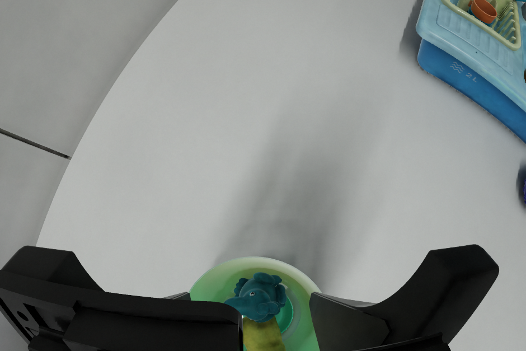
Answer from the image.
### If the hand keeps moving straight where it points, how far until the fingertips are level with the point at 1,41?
Roughly 17.3 cm ahead of the tips.

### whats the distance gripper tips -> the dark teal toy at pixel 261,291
10.6 cm.

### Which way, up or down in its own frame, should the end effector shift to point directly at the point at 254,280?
To aim directly at the point at 254,280, the end effector must shift, in its own frame, down.

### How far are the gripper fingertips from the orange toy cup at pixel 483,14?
Roughly 44.6 cm.

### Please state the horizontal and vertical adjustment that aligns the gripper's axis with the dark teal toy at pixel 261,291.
Move the gripper 1.2 cm right and 7.6 cm down.

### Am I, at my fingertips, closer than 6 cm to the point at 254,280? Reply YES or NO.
NO

